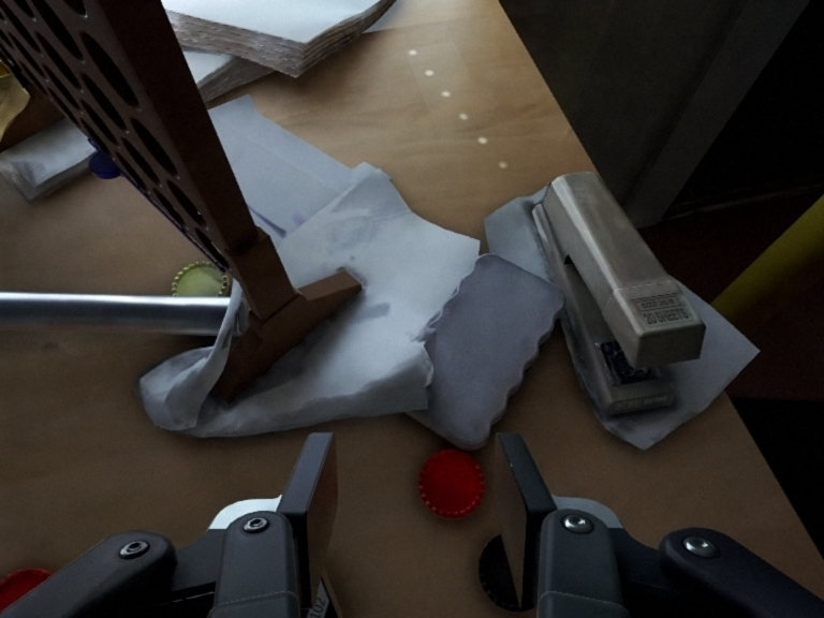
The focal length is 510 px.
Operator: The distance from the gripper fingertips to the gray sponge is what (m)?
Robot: 0.143 metres
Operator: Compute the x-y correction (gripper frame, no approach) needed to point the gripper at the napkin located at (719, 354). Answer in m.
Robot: Right: 0.168 metres / down: 0.013 metres
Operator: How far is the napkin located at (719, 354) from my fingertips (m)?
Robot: 0.221 metres
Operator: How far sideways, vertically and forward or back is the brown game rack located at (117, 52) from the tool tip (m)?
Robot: Left: 0.081 metres / up: 0.109 metres / forward: 0.025 metres
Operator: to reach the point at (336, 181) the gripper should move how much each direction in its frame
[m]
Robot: Left: 0.053 metres / up: 0.082 metres / forward: 0.235 metres
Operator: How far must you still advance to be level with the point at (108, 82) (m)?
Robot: 0.056 metres
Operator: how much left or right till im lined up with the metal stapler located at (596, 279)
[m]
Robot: Right: 0.094 metres
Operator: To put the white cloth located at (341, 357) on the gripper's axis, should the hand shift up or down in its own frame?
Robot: Down
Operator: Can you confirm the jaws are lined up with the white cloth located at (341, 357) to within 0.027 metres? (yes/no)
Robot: No
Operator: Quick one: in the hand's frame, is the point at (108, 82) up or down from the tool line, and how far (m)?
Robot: Up: 0.108 metres
